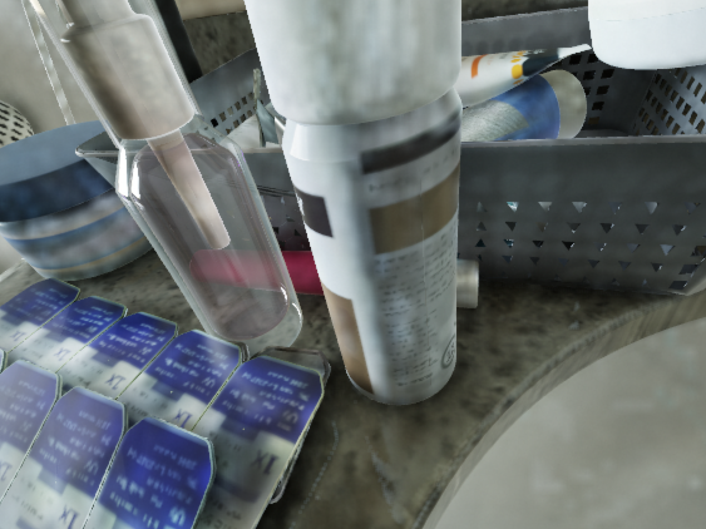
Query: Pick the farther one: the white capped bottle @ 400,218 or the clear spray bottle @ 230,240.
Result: the clear spray bottle
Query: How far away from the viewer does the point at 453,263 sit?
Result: 91 mm
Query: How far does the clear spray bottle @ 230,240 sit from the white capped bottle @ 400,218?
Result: 51 mm
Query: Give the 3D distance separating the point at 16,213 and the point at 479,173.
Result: 179 mm
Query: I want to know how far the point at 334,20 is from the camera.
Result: 53 mm
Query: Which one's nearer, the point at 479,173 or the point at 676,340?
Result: the point at 479,173
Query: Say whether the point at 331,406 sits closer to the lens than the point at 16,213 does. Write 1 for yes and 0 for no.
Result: 1
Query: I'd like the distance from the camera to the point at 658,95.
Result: 182 mm
